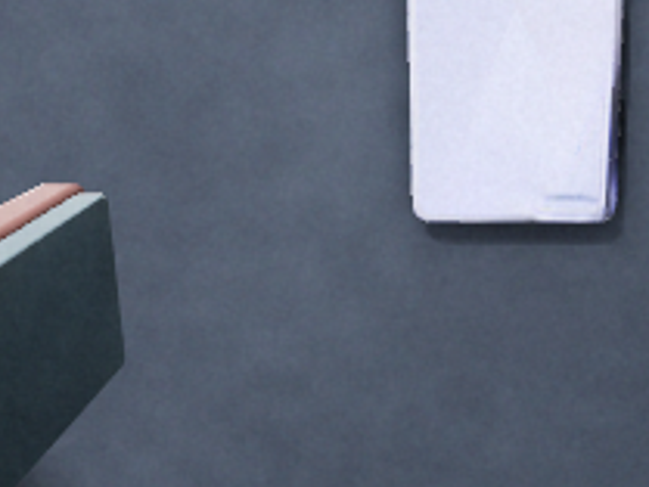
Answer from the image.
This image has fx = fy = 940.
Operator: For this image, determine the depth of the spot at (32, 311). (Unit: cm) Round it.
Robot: 9 centimetres.
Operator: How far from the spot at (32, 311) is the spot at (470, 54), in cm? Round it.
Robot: 24 centimetres.
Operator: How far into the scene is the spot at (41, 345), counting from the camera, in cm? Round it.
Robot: 9 centimetres.
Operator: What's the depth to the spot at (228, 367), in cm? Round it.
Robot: 38 centimetres.
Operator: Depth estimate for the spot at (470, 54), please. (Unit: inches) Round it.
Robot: 12 inches.
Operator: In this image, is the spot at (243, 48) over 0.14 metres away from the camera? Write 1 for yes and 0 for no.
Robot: 1
